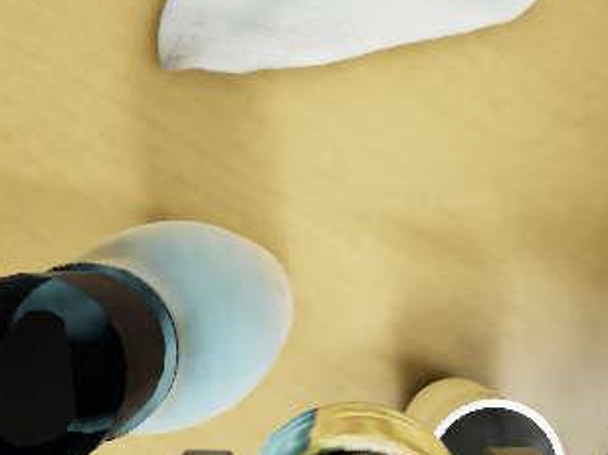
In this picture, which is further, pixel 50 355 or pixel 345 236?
pixel 345 236

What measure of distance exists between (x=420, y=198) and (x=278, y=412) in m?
0.132

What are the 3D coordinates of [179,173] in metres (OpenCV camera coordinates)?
(-0.064, -0.028, 0.387)

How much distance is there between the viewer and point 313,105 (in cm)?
39.0

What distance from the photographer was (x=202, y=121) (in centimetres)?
38.9

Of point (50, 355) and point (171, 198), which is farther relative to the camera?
point (171, 198)

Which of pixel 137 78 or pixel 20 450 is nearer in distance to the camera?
pixel 20 450

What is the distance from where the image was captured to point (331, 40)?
380 mm

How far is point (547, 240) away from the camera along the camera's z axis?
385 mm

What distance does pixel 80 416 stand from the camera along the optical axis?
0.488 ft

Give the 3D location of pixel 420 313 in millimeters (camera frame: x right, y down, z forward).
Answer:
(60, 45, 383)

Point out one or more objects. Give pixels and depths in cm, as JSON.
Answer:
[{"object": "light blue bottle", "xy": [137, 311], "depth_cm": 13.7}]

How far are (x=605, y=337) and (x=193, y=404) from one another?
273mm

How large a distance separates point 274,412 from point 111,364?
241mm

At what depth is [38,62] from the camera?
1.281 ft

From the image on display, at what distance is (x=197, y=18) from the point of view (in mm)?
379

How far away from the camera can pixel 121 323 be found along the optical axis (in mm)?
123

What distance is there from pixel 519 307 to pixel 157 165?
20.1cm
